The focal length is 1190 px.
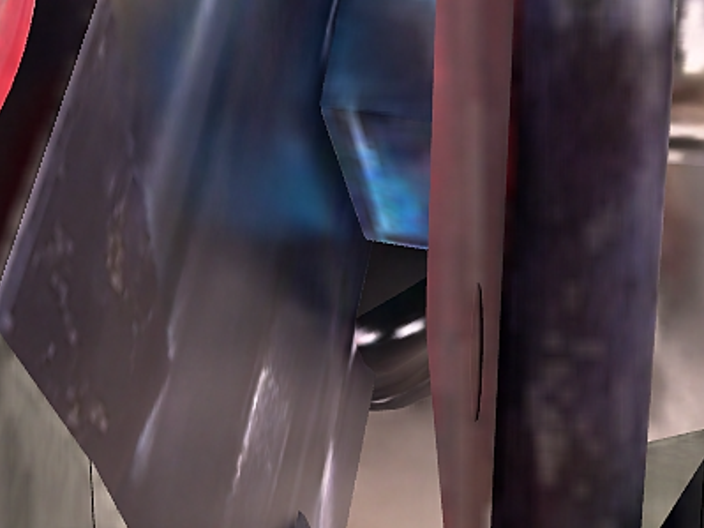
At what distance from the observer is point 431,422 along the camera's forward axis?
1.490 meters

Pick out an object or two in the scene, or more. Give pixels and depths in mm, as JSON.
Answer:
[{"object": "dark grey smartphone", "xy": [546, 301], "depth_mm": 79}]

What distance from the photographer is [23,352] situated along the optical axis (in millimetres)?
380

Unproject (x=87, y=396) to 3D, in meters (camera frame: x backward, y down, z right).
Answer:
(-0.432, 0.048, -0.095)

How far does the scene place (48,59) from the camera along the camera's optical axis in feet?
1.280

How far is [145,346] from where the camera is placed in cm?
48.2

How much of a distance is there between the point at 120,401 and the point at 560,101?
0.406m

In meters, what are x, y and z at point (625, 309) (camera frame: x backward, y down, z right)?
(-0.079, 0.003, 0.018)

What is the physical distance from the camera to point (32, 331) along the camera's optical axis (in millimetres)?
384

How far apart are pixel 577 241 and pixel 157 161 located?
405 millimetres

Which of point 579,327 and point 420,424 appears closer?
point 579,327

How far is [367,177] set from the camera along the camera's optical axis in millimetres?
778

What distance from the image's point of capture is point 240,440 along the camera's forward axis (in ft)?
2.084

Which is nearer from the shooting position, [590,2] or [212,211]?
[590,2]

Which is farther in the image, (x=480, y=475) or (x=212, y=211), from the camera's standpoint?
(x=212, y=211)

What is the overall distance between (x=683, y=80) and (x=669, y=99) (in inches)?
53.96

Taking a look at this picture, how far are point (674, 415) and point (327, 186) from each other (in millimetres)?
832

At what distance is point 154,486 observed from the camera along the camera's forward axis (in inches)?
20.18
